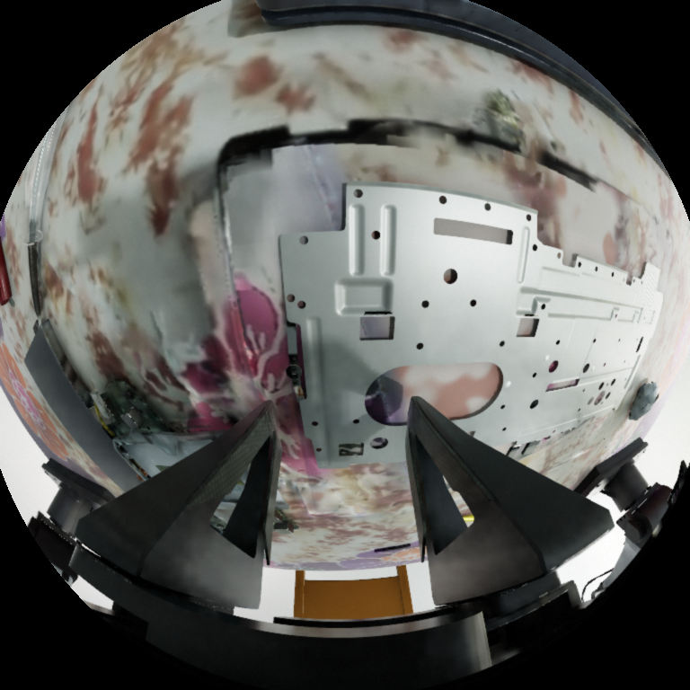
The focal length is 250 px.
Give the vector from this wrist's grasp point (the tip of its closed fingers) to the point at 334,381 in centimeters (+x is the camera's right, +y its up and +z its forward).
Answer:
(-0.2, 1.3, 0.2)

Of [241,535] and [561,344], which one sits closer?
[241,535]

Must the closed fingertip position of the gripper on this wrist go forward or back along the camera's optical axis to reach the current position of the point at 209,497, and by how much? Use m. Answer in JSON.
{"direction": "back", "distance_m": 0.054}

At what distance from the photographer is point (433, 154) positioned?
0.062 metres

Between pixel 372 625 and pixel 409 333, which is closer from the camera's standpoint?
pixel 372 625

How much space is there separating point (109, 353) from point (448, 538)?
0.172m

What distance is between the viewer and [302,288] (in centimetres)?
8.1

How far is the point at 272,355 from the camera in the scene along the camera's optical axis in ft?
0.311

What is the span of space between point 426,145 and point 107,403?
7.65 inches

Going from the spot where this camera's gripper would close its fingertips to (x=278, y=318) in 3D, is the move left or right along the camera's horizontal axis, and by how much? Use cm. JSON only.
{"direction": "left", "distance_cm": 2.2}

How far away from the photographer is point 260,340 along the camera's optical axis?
3.61 inches

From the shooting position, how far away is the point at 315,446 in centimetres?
11.6

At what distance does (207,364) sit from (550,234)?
15.5 centimetres

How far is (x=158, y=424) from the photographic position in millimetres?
107

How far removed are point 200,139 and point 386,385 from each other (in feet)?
0.391

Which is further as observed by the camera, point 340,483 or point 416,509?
point 340,483

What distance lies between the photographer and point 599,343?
0.316 feet

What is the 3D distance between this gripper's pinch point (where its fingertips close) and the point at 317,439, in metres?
0.028

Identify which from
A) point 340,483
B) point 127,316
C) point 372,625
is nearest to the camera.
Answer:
point 372,625

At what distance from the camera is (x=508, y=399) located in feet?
0.356

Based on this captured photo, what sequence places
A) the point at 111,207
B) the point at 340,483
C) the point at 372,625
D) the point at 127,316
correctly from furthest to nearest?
the point at 340,483
the point at 127,316
the point at 111,207
the point at 372,625

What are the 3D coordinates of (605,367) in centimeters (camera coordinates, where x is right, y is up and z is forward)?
(17.9, -1.6, 10.6)

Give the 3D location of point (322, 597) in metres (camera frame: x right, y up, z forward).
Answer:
(-0.075, -0.864, 0.550)

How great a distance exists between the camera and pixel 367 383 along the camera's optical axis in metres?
0.099

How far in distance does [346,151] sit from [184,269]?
0.069 metres

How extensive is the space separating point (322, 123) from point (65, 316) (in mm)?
163

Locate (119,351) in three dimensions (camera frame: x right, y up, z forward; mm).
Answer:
(-114, -3, 91)
